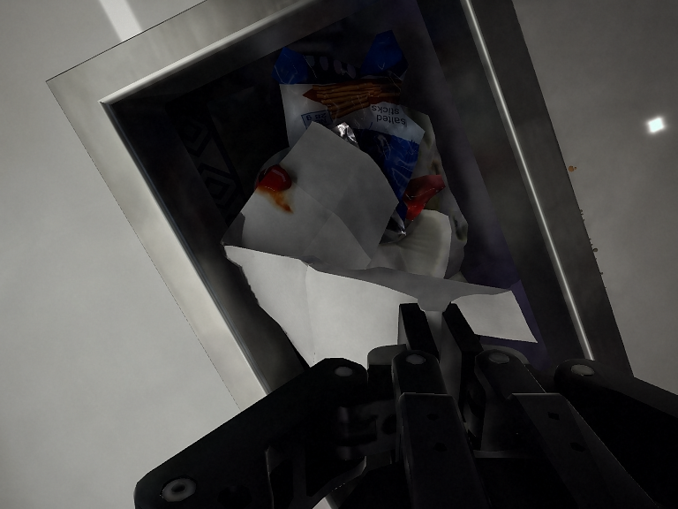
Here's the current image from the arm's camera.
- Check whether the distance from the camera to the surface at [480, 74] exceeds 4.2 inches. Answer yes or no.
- yes
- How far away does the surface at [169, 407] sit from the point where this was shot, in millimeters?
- 254 millimeters
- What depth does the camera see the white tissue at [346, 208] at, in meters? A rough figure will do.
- 0.33 meters
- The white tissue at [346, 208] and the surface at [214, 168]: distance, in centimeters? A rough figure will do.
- 17 centimeters
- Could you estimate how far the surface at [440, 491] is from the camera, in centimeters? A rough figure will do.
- 8 centimeters
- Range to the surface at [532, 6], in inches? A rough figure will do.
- 8 inches
